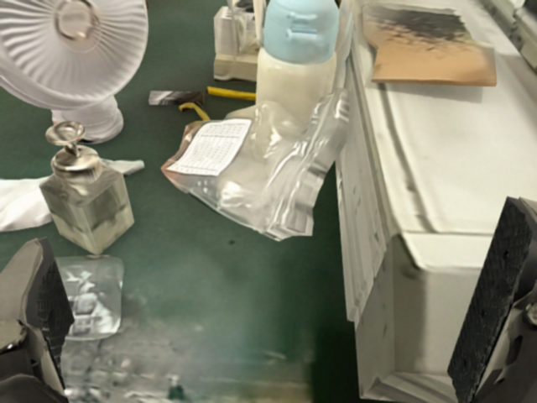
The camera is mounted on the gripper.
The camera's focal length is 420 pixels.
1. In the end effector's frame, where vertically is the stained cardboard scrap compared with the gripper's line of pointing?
7 millimetres up.
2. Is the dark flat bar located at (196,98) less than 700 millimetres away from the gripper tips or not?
Yes.
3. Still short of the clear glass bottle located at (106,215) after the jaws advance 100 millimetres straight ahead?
Yes.
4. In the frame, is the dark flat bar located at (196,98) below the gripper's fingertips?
No.
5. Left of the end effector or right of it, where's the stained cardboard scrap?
Right.
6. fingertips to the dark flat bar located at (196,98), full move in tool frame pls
93 millimetres left, 96 millimetres down, 424 millimetres forward.
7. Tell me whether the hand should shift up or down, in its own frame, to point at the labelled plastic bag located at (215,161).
Down.
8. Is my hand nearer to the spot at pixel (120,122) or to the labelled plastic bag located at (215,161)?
The labelled plastic bag located at (215,161).
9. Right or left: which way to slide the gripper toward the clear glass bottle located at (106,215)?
Left.
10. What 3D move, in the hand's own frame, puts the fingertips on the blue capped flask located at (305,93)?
36 millimetres right, 50 millimetres down, 296 millimetres forward.
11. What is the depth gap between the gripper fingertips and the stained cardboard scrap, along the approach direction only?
303 millimetres.
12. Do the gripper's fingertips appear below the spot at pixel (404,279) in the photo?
No.
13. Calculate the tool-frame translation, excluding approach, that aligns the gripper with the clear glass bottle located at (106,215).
136 millimetres left, 119 millimetres down.
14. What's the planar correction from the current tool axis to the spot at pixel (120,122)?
174 millimetres left, 104 millimetres down.
